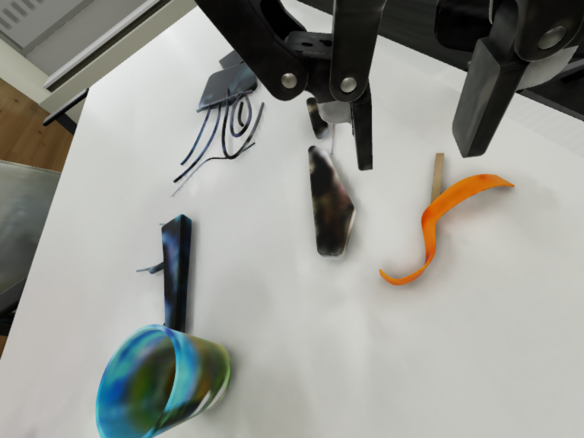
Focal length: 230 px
Give me the range from the camera to the dark elongated block at (322, 175).
[A] 52 centimeters
[B] 27 centimeters
-> B
The cup at (169, 394) and the dark blue case at (173, 291): which one is nearer to the camera?
[A] the dark blue case
[B] the cup
-> B
farther from camera: the point at (8, 247) or the light brown stick at (439, 156)?
[A] the point at (8, 247)
[B] the light brown stick at (439, 156)
-> A
The point at (429, 68) is how far from the dark blue case at (173, 291)?
[A] 42 centimeters
[B] 21 centimeters
[C] 85 centimeters
-> A
how far apart the light brown stick at (439, 156) and the dark elongated block at (322, 175)
[A] 26 centimeters
[B] 12 centimeters
-> B
Tell me the distance between the camera and the point at (76, 347).
[A] 31 centimeters
[B] 17 centimeters
-> A
Camera-wise, the point at (199, 165) or the point at (542, 417), which is closer?
[A] the point at (542, 417)
[B] the point at (199, 165)
-> A
